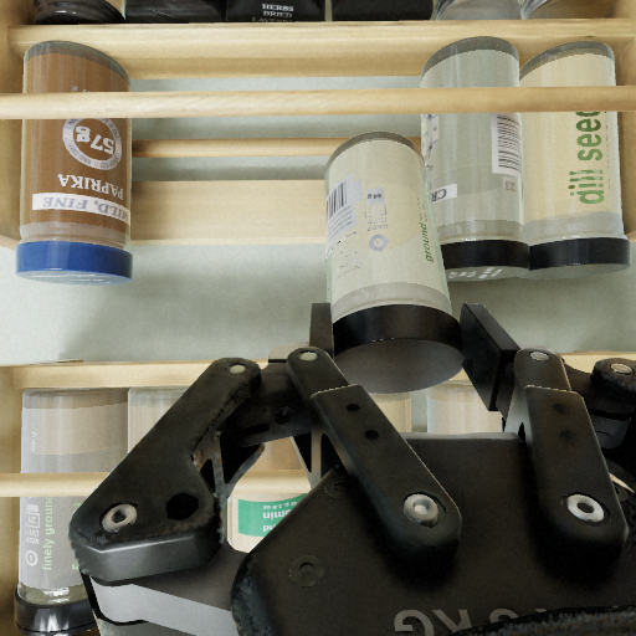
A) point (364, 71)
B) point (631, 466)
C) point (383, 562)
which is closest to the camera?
point (383, 562)

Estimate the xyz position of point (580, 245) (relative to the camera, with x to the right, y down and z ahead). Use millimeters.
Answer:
(117, -32, 201)

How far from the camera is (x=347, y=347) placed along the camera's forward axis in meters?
0.150

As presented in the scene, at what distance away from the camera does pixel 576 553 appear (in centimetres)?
6.7

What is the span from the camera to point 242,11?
22.1cm

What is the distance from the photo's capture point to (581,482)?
7.4 cm

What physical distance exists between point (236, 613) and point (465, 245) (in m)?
0.172

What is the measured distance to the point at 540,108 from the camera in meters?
0.188

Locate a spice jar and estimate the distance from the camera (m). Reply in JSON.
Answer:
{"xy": [363, 209], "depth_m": 0.176}

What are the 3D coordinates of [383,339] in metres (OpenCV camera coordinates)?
(0.021, 0.007, 0.145)

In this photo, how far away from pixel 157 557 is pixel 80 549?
0.012 m

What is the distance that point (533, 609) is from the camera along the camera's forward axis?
62mm

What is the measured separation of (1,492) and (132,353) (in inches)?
3.92

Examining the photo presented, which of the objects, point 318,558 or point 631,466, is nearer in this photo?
point 318,558

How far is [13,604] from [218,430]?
191 millimetres

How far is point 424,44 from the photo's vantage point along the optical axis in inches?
8.35

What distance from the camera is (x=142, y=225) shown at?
25.7cm

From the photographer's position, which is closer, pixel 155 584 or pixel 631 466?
pixel 155 584
